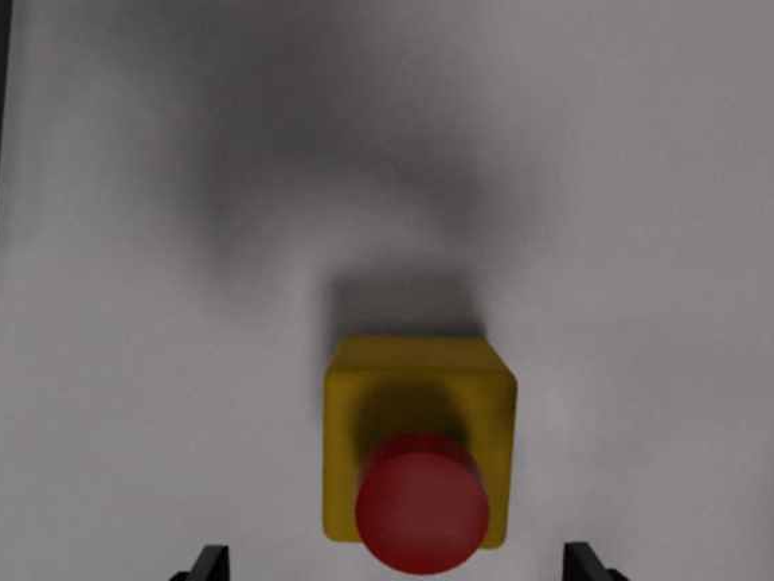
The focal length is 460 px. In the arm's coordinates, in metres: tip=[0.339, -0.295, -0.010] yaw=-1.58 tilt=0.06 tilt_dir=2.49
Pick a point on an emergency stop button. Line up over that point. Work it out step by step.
Emergency stop button: pixel (397, 421)
Where the gripper would land: (395, 538)
Gap right in the image ≈ 0.001 m
Gap up in the image ≈ 0.023 m
Image right, in the arm's axes = (cos(yaw), sin(yaw)) = (cos(-1.58), sin(-1.58)) = (-0.009, -1.000)
Image up, in the arm's axes = (-sin(yaw), cos(yaw)) = (1.000, -0.009)
Move = gap right × image right + gap up × image up = 0.001 × (-0.009, -1.000) + 0.023 × (1.000, -0.009) = (0.023, -0.001) m
New position = tip + move = (0.339, -0.295) + (0.023, -0.001) = (0.362, -0.296) m
Distance to move = √(0.023² + (-0.001)²) = 0.023 m
Lined up before moving (within 0.02 m)? 0.023 ≥ 0.02, so no
